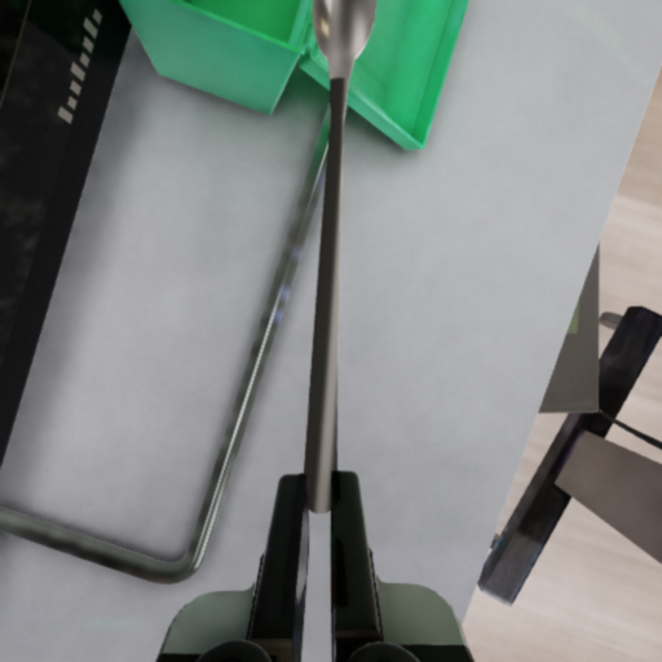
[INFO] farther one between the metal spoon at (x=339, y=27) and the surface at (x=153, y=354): the surface at (x=153, y=354)
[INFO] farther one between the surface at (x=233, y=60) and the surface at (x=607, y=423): the surface at (x=607, y=423)
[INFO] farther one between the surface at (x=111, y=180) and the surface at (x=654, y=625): the surface at (x=654, y=625)
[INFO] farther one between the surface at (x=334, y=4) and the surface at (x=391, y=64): the surface at (x=391, y=64)
